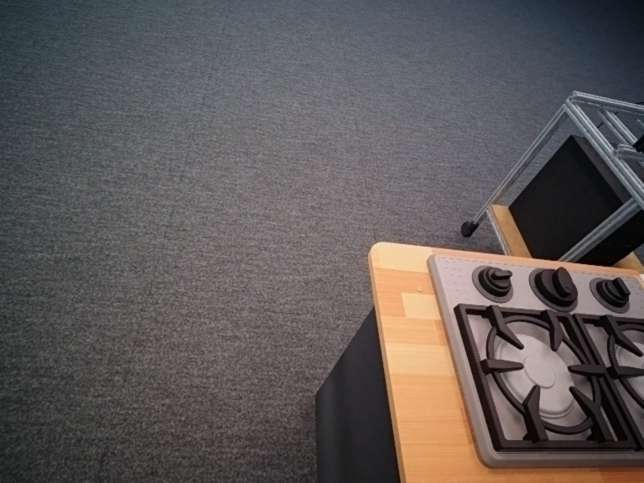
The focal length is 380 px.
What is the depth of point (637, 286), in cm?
47.6
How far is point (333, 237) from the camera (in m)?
1.138
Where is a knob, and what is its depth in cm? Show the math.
Pixel: (561, 293)
Endpoints: (547, 269), (566, 306)
Apparent size = sqrt((566 - 547)**2 + (306 - 269)**2) = 42 px
Actual size ~ 4.6 cm
Depth = focal length * actual size / apparent size = 380 * 4.6 / 42 = 41.6 cm
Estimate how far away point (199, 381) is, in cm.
80.0
